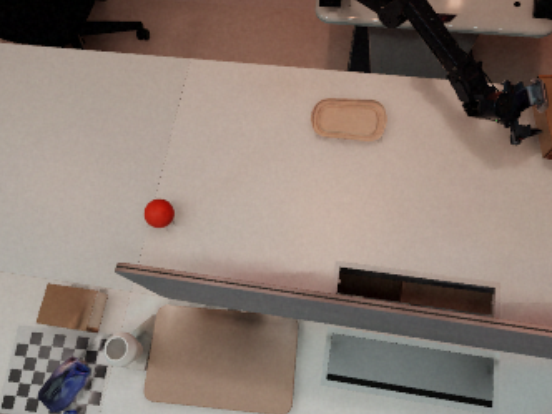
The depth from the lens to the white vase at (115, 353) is 1.1m.
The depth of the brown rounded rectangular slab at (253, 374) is 1.1m.
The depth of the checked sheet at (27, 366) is 1.2m.
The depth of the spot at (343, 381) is 1.1m.
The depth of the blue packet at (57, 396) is 1.1m.
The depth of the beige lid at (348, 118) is 1.3m.
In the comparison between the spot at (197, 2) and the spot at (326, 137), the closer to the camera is the spot at (326, 137).
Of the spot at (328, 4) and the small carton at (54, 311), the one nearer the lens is the small carton at (54, 311).
